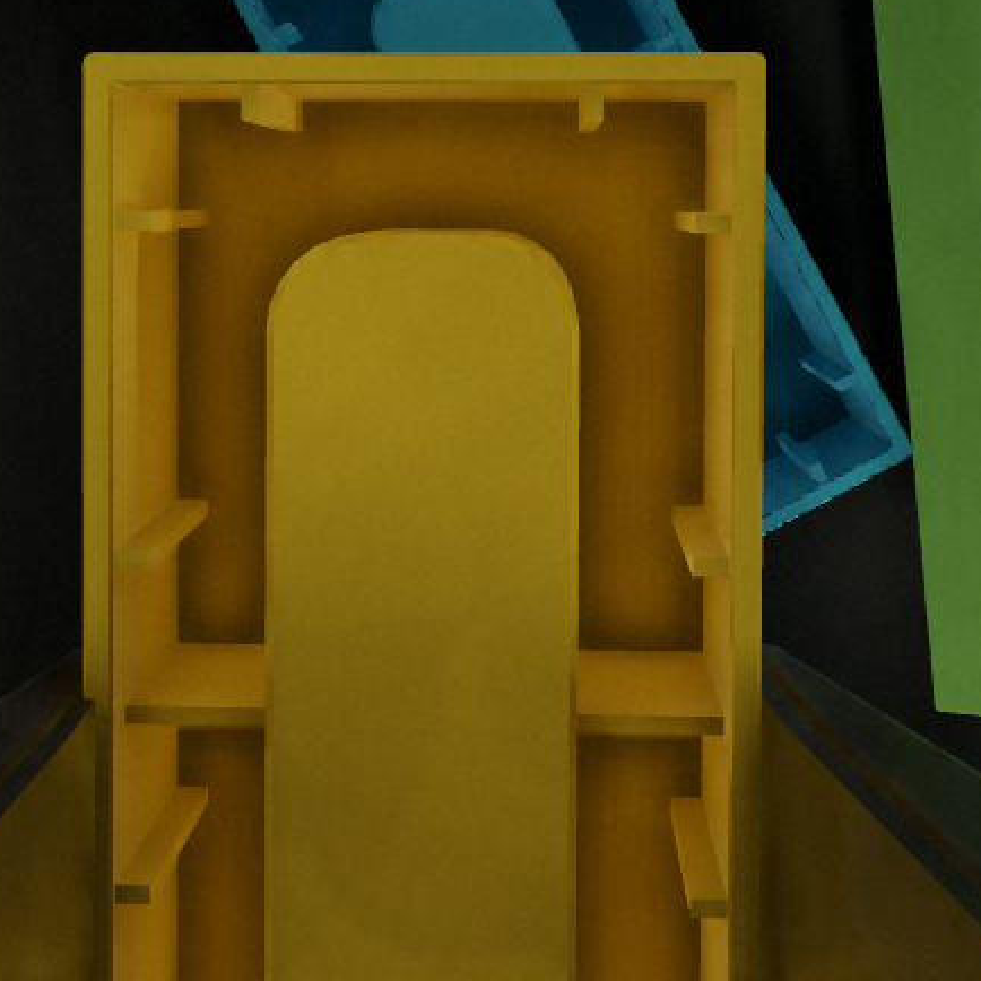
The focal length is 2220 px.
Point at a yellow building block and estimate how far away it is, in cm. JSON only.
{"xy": [448, 710], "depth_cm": 10.4}
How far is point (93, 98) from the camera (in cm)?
10.3
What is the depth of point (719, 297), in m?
0.109
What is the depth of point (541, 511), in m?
0.103
